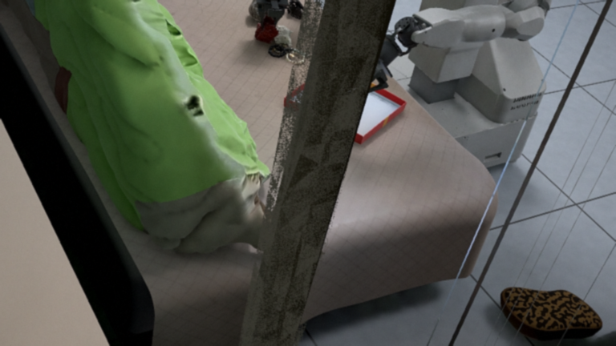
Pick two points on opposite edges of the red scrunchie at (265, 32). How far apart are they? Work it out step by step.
Physical size ≈ 8.5 cm
Opposite edges: (258, 40), (274, 20)
Size in pixels = √((274 - 258)² + (40 - 20)²) = 26 px
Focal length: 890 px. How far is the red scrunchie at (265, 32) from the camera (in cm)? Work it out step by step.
Distance from the camera = focal length · physical size / size in pixels = 890 · 8.5 / 26 = 291.0 cm
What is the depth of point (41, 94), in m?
2.431
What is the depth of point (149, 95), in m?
1.850
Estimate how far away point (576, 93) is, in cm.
374.8
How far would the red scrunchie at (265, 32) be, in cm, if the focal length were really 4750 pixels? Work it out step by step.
Distance from the camera = focal length · physical size / size in pixels = 4750 · 8.5 / 26 = 1552.9 cm
